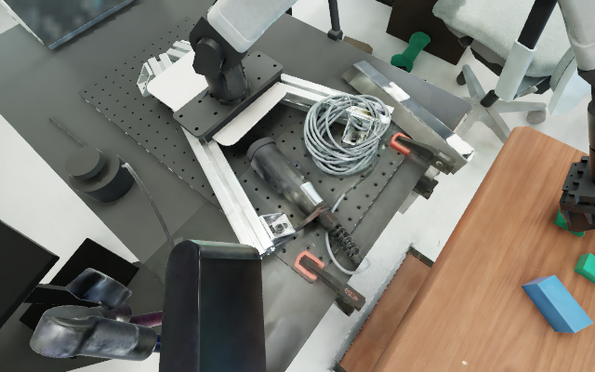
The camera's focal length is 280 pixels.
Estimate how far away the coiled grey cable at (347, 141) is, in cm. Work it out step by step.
Actual size ≈ 13.5 cm
Opposite edges: (347, 94), (347, 172)
Apparent size = 172 - 94 = 78 px
Depth = focal length * actual size / apparent size = 280 * 13.5 / 78 = 48.5 cm
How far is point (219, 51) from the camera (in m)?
0.347
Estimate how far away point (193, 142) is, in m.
0.458
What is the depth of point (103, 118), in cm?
55.3
